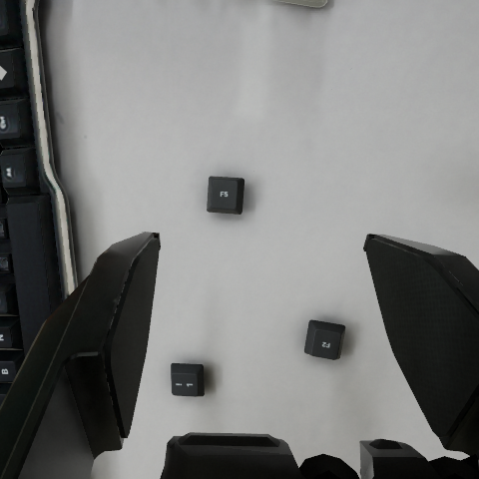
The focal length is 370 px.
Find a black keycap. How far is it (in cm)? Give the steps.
Position in the image: (193, 386)
Edges: (170, 380), (203, 380)
Size in pixels = 203 - 170 = 33 px
Physical size ≈ 1.8 cm
Distance = focal length * physical size / size in pixels = 370 * 1.8 / 33 = 20.2 cm
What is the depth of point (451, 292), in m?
0.070
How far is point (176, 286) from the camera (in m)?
0.205
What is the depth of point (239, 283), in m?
0.200
